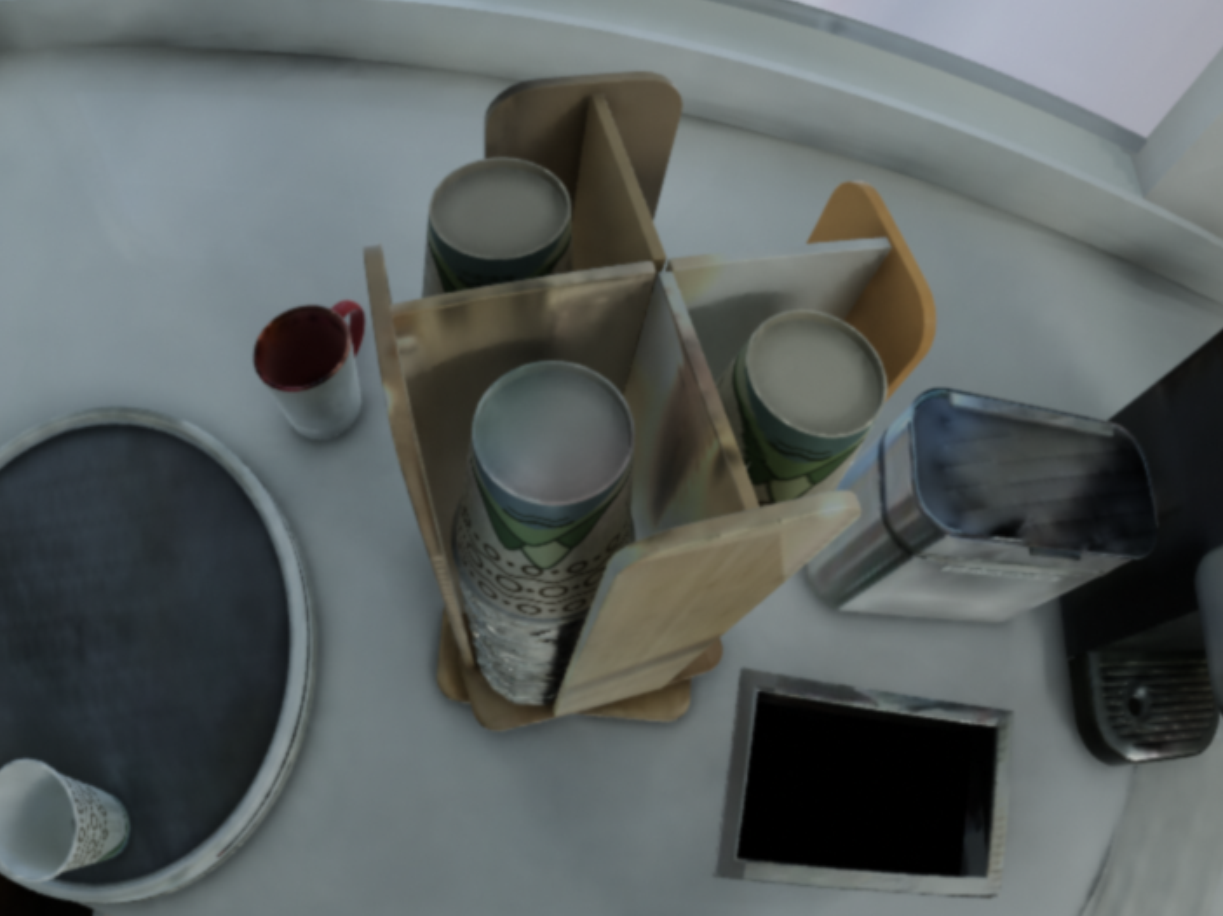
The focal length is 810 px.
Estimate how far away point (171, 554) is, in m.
0.619
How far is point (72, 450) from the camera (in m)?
0.627
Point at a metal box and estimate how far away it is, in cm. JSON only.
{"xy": [999, 498], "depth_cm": 57.8}
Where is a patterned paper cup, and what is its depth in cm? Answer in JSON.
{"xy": [44, 814], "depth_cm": 47.6}
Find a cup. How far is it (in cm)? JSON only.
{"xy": [563, 525], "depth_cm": 28.6}
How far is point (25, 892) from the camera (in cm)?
100.5
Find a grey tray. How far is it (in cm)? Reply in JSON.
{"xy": [197, 662], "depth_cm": 59.4}
